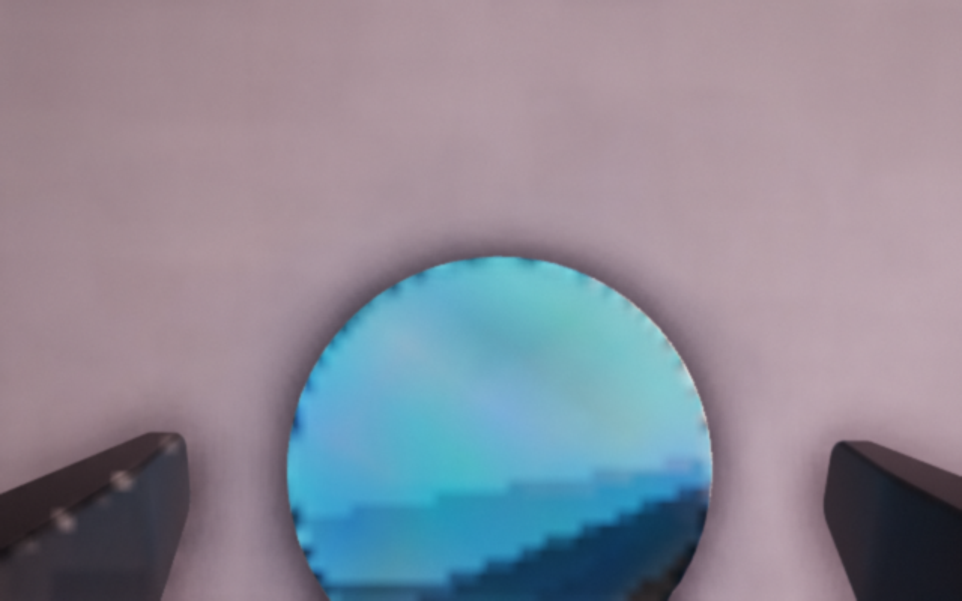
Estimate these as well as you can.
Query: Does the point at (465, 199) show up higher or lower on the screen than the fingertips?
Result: Higher.
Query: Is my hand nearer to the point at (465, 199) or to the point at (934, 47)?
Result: The point at (465, 199).
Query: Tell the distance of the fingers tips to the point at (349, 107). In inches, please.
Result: 2.2 inches.
